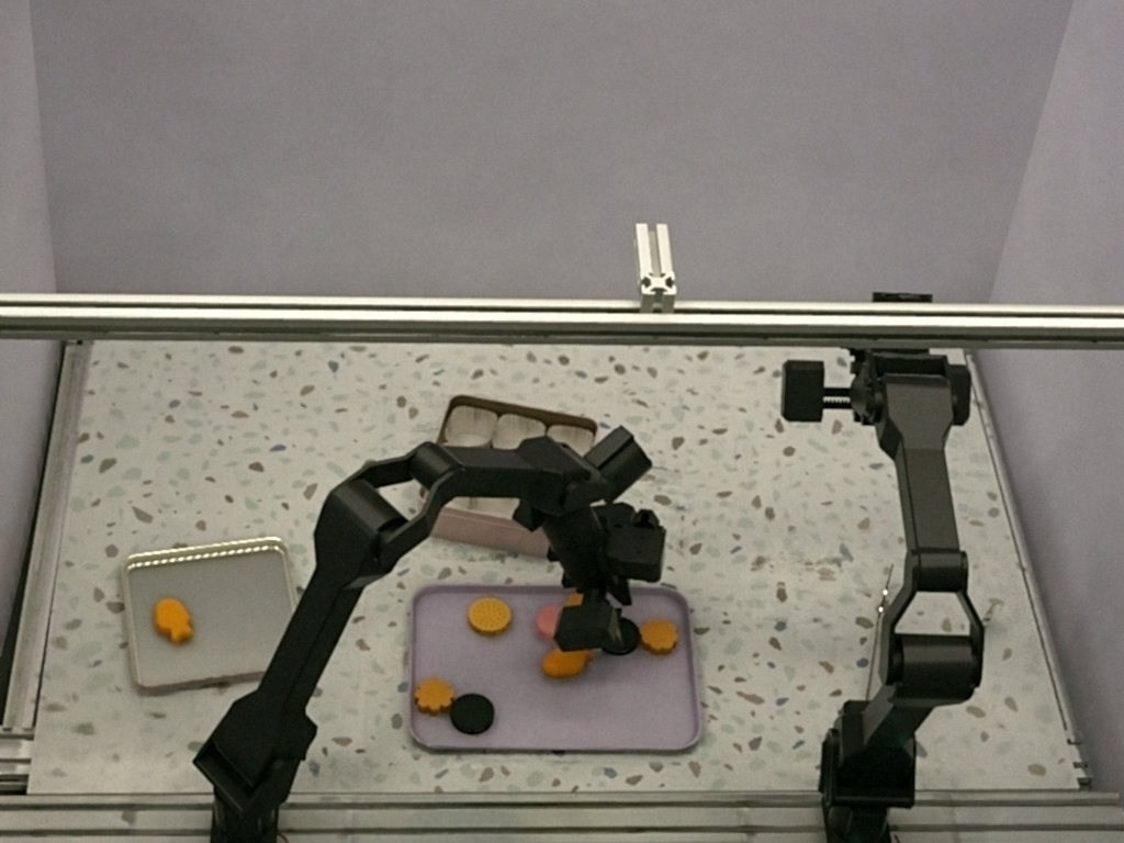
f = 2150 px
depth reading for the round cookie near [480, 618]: 231 cm.
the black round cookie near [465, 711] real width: 5 cm.
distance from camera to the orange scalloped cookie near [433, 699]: 223 cm.
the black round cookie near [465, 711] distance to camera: 223 cm.
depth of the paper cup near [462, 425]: 252 cm.
